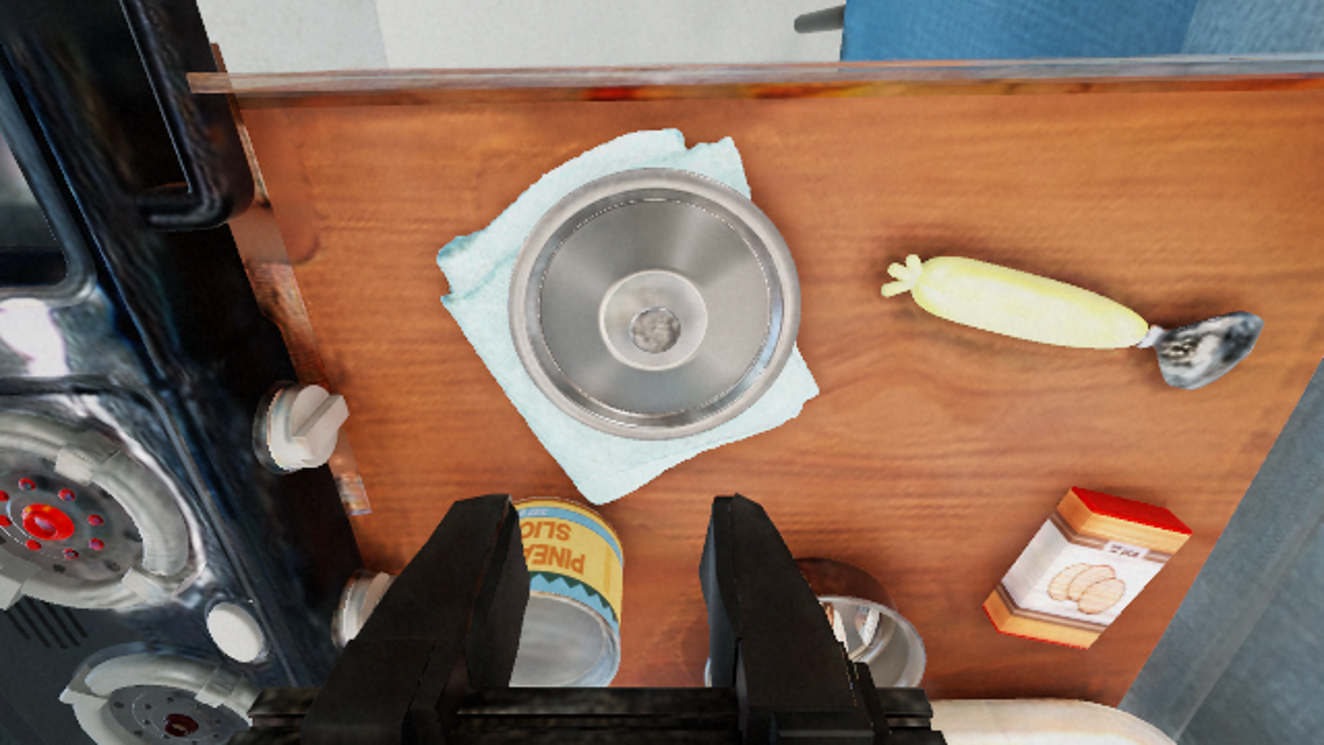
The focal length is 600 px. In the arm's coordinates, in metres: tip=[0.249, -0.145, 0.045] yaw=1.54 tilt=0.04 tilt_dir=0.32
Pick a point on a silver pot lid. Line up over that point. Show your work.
Silver pot lid: at (714, 305)
Going straight down, the gripper lands at: (631, 342)
Error right in the image: about 0.029 m
Error up in the image: about 0.014 m
Image right, in the arm's axes = (cos(yaw), sin(yaw)) = (cos(1.54), sin(1.54)) = (0.031, 1.000)
Image up, in the arm's axes = (-sin(yaw), cos(yaw)) = (-1.000, 0.031)
Move = error right * image right + error up * image up = 0.029 * (0.031, 1.000) + 0.014 * (-1.000, 0.031) = (-0.013, 0.029) m
Goal = tip + move = (0.249, -0.145) + (-0.013, 0.029) = (0.236, -0.116) m
Distance to move = sqrt((-0.013)^2 + 0.029^2) = 0.032 m
Lined up to begin with (within 0.02 m)? 0.032 >= 0.02, so no
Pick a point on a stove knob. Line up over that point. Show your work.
Stove knob: at (309, 429)
Going straight down, the gripper lands at: (631, 342)
Error right in the image: about -0.110 m
Error up in the image: about -0.024 m
Image right, in the arm's axes = (cos(yaw), sin(yaw)) = (cos(1.54), sin(1.54)) = (0.031, 1.000)
Image up, in the arm's axes = (-sin(yaw), cos(yaw)) = (-1.000, 0.031)
Move = error right * image right + error up * image up = -0.110 * (0.031, 1.000) + (-0.024) * (-1.000, 0.031) = (0.021, -0.111) m
Goal = tip + move = (0.249, -0.145) + (0.021, -0.111) = (0.270, -0.256) m
Distance to move = sqrt(0.021^2 + (-0.111)^2) = 0.113 m
Lined up to begin with (within 0.02 m)? 0.113 >= 0.02, so no
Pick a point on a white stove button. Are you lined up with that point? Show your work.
White stove button: at (241, 623)
Going straight down, the gripper lands at: (631, 342)
Error right in the image: about -0.148 m
Error up in the image: about -0.100 m
Image right, in the arm's axes = (cos(yaw), sin(yaw)) = (cos(1.54), sin(1.54)) = (0.031, 1.000)
Image up, in the arm's axes = (-sin(yaw), cos(yaw)) = (-1.000, 0.031)
Move = error right * image right + error up * image up = -0.148 * (0.031, 1.000) + (-0.100) * (-1.000, 0.031) = (0.095, -0.151) m
Goal = tip + move = (0.249, -0.145) + (0.095, -0.151) = (0.344, -0.296) m
Distance to move = sqrt(0.095^2 + (-0.151)^2) = 0.178 m
Lined up (within 0.02 m)? 0.178 >= 0.02, so no
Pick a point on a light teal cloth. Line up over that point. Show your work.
Light teal cloth: at (607, 472)
Going straight down, the gripper lands at: (631, 342)
Error right in the image: about -0.011 m
Error up in the image: about -0.059 m
Image right, in the arm's axes = (cos(yaw), sin(yaw)) = (cos(1.54), sin(1.54)) = (0.031, 1.000)
Image up, in the arm's axes = (-sin(yaw), cos(yaw)) = (-1.000, 0.031)
Move = error right * image right + error up * image up = -0.011 * (0.031, 1.000) + (-0.059) * (-1.000, 0.031) = (0.059, -0.013) m
Goal = tip + move = (0.249, -0.145) + (0.059, -0.013) = (0.308, -0.158) m
Distance to move = sqrt(0.059^2 + (-0.013)^2) = 0.060 m
Lined up to begin with (within 0.02 m)? 0.060 >= 0.02, so no
